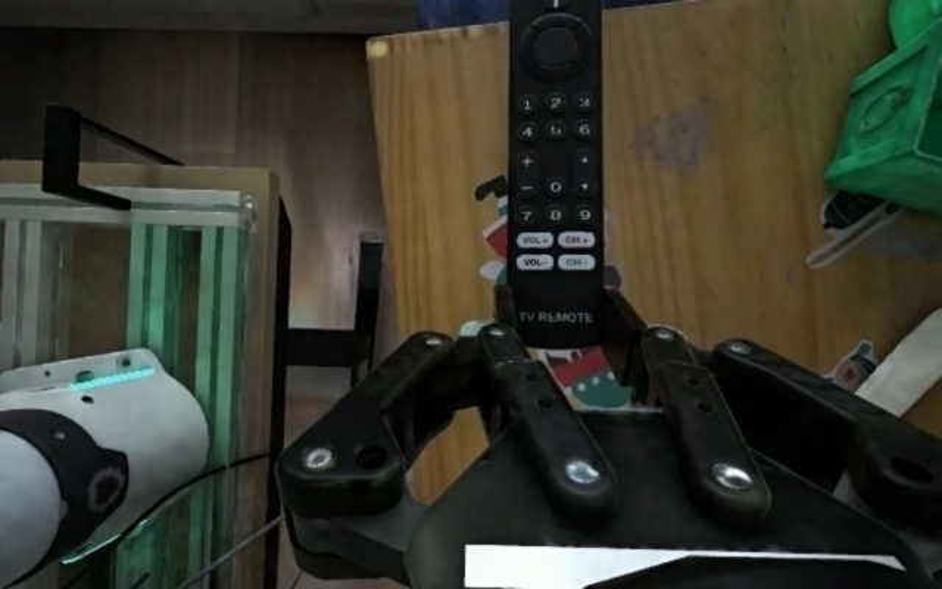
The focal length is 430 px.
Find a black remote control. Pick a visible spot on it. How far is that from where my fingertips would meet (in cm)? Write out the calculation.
Where the fingertips would meet: at (552, 306), depth ≈ 17.2 cm
Black remote control: at (564, 77), depth ≈ 16.8 cm
Forward = object depth - fingertip depth = 16.8 - 17.2 = -0.4 cm
Right of the fingertips ≈ 0.4 cm
Down from the fingertips ≈ -9.0 cm
Straight-line distance = sqrt(forward^2 + right^2 + down^2) = sqrt((-0.4)^2 + 0.4^2 + (-9.0)^2) = 9.0 cm
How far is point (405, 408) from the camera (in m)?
0.102
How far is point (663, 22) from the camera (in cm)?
26.8
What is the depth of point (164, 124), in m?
1.236
